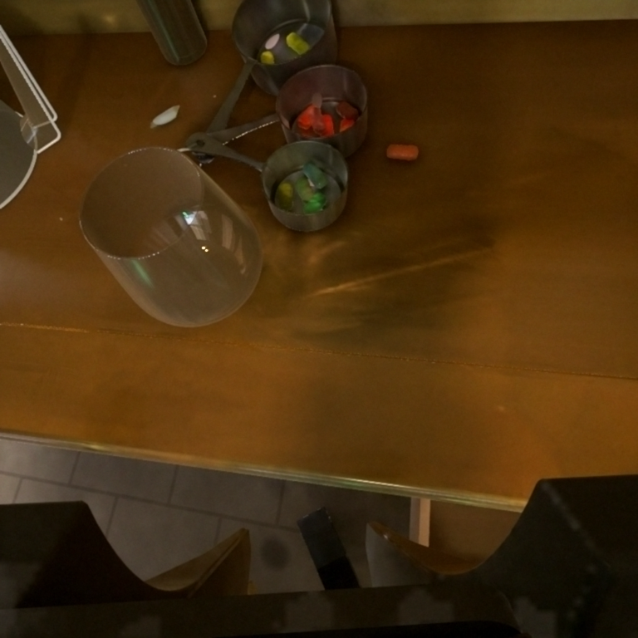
what depth is the surface at <76, 240> at
In mm, please. 362 mm.
What is the depth value of the clear stemless glass at <200, 258> in mm? 236 mm.
How far apart, point to point, are the orange jelly sweet at <404, 154> and the clear stemless glass at <200, 258> in mm? 191 mm.
Compute the depth of the orange jelly sweet at <404, 154> in camera coordinates. In mm, please. 339 mm.
Measured from the camera, is the surface at <51, 25> farther than the surface at <317, 273>? Return a boolean. True
When you look at this picture and think about how far things are from the camera, which would you say is nearer, the surface at <154, 580> or the surface at <532, 251>? The surface at <154, 580>.
How far does the surface at <511, 123> lie from the point of view of this shot in mm? 344 mm.
